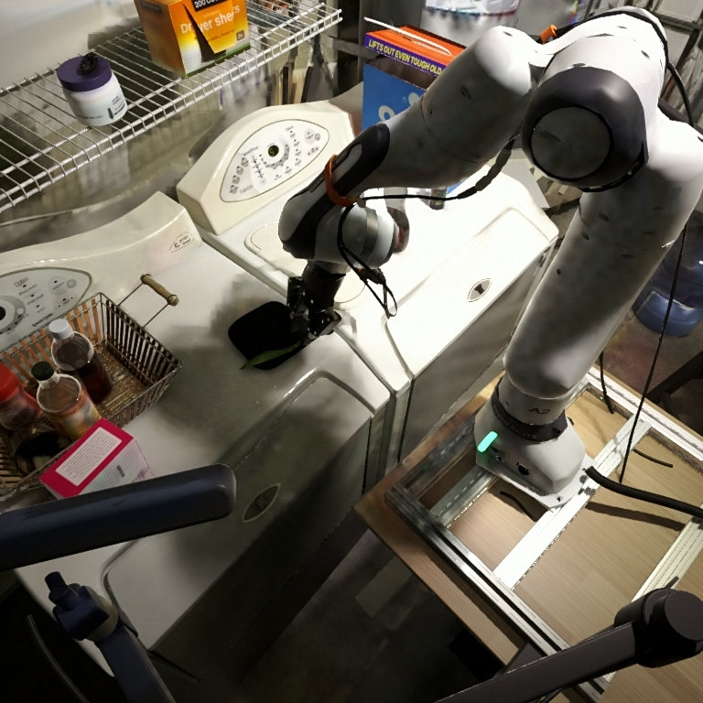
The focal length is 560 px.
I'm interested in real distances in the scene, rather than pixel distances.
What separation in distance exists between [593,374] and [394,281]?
0.46m

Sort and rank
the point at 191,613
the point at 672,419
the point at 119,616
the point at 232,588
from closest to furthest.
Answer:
the point at 119,616, the point at 191,613, the point at 232,588, the point at 672,419

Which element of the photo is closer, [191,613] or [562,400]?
[562,400]

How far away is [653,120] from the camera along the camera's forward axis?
0.53m

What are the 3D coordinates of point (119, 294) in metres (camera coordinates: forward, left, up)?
(1.176, 0.491, 0.121)

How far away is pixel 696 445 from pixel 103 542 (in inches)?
42.08

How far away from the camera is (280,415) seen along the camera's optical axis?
3.472 ft

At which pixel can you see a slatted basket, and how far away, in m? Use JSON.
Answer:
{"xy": [175, 300], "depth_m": 1.037}

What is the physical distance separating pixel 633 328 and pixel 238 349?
1908 mm

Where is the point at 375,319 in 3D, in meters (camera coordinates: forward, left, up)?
(1.168, -0.051, 0.068)

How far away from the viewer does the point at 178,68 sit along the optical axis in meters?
1.11

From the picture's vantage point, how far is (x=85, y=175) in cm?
136.3

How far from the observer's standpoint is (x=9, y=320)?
104.0 centimetres

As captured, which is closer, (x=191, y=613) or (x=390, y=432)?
(x=191, y=613)

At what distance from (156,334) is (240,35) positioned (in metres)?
0.65

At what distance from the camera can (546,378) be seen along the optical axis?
70.5cm

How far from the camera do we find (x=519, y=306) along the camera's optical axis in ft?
5.19

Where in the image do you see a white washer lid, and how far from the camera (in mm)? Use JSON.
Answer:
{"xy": [465, 321], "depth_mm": 1260}

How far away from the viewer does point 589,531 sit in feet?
3.25
